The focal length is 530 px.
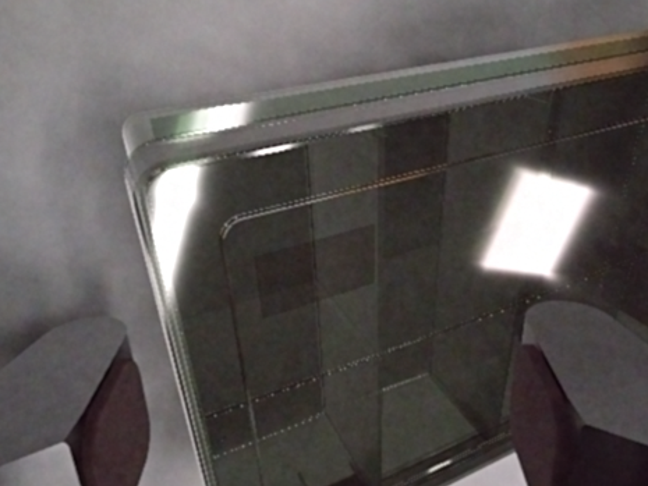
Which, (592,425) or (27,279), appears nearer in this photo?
(592,425)

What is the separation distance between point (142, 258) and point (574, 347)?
11.1cm

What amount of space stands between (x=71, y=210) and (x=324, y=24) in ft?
0.262

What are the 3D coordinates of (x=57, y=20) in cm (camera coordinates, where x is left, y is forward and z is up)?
(5.7, 11.4, 4.8)

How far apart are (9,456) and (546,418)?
0.101 metres

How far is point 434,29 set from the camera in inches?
6.02

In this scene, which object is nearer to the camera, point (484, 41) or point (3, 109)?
point (3, 109)

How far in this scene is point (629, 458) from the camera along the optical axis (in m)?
0.093

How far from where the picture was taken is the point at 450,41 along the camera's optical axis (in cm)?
15.7

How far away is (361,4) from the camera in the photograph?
14.1 centimetres

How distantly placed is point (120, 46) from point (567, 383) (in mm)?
120

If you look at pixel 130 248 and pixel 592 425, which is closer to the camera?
pixel 592 425

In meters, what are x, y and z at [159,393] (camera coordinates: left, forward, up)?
(0.052, 0.170, -0.048)

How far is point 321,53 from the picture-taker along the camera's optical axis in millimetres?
142

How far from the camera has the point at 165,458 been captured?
0.184 meters

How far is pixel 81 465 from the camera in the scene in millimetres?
102

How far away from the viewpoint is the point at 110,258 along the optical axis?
0.143 metres
